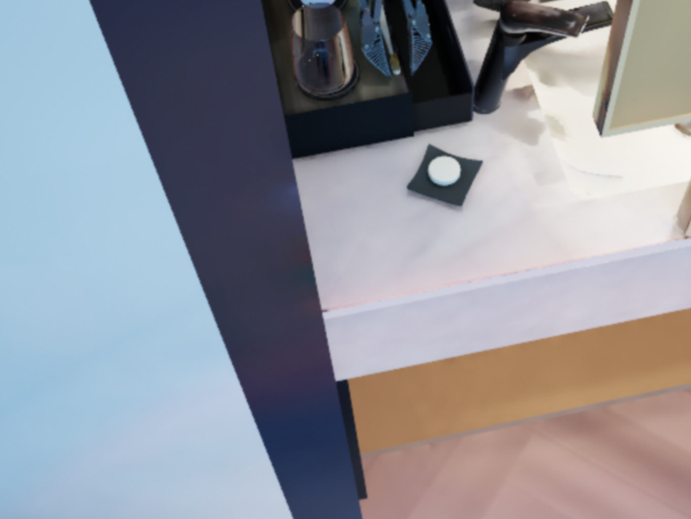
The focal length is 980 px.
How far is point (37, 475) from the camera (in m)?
1.451
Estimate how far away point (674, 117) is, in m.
1.063
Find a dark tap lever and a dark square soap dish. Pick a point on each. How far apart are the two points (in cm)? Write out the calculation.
Dark tap lever: at (513, 13), depth ≈ 124.7 cm
Dark square soap dish: at (444, 194), depth ≈ 131.6 cm
Offset in the image plane ≈ 23.4 cm
Depth offset = 131.6 − 124.7 = 6.9 cm
Distance = √(offset in the image plane² + depth offset²) = √(23.4² + 6.9²) = 24.4 cm
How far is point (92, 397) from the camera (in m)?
1.282
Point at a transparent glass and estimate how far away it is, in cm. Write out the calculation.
Location: (322, 55)
Edge pixels: (291, 51), (350, 44)
Size in the image = √((350 − 291)² + (51 − 44)²) = 59 px
True size ≈ 7.5 cm
Depth = focal length × true size / size in the image = 980 × 7.5 / 59 = 124.6 cm
